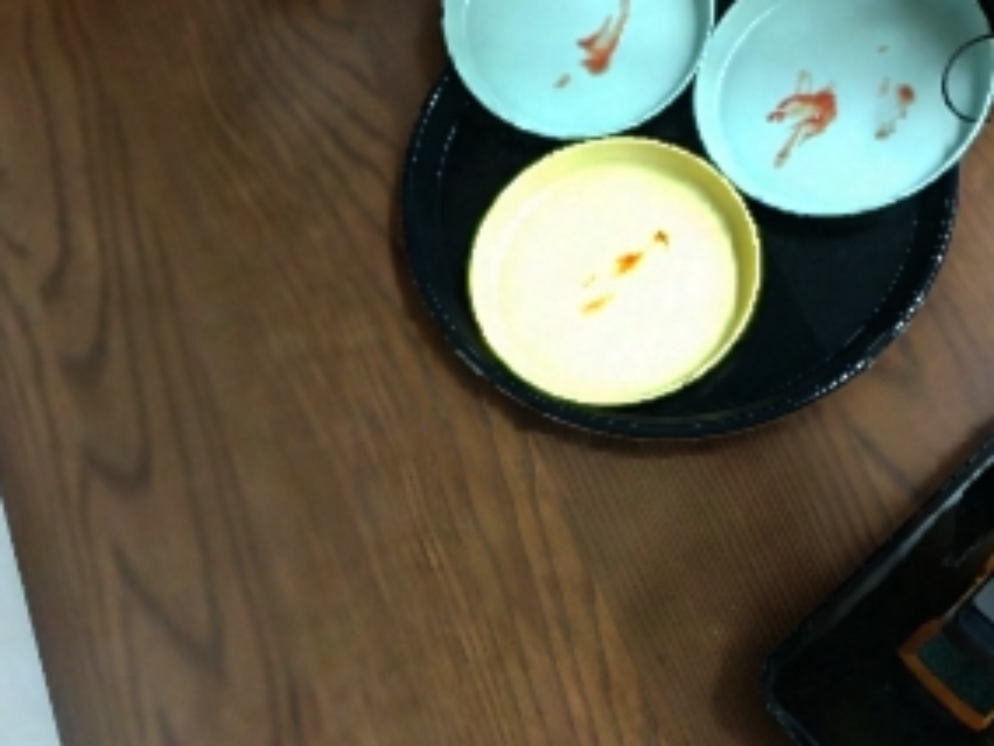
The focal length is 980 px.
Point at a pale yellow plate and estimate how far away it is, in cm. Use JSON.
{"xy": [607, 243], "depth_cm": 64.8}
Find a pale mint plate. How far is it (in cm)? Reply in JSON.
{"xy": [530, 15], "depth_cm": 68.5}
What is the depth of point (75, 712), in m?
0.620
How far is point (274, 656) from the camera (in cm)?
61.1
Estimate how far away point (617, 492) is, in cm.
60.8
